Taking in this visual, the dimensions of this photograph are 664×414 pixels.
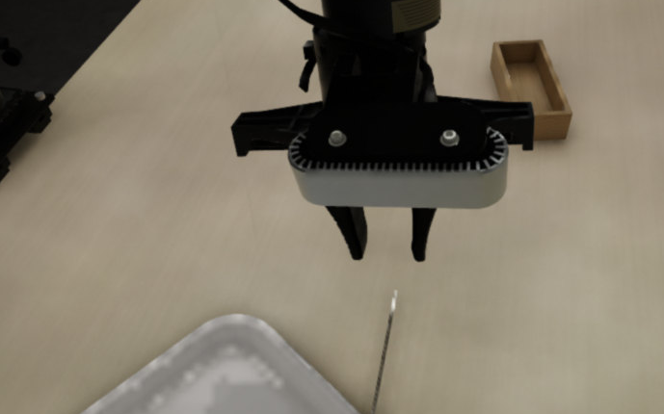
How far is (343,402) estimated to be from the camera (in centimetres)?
38.8

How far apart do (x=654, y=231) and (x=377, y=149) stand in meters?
0.33

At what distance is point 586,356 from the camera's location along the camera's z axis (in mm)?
422

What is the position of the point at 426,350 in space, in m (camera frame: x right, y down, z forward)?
(0.063, 0.097, 0.432)

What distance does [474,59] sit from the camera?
2.172 feet

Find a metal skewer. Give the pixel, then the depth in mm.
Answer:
(377,396), 386 mm

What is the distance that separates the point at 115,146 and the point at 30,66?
1689 mm

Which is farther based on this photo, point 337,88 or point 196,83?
point 196,83

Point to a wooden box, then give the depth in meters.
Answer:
(509, 65), 0.638 meters

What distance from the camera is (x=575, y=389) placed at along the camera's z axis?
1.333 ft

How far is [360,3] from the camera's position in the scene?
11.21 inches

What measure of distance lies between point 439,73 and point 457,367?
0.33 m

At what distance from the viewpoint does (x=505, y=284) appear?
1.526 feet

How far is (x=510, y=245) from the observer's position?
0.49 meters

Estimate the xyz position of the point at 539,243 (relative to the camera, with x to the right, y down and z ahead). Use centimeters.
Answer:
(15.8, 2.8, 49.0)

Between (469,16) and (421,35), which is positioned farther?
(469,16)

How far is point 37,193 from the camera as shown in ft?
1.84

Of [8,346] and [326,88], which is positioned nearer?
[326,88]

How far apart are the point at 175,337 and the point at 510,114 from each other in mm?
272
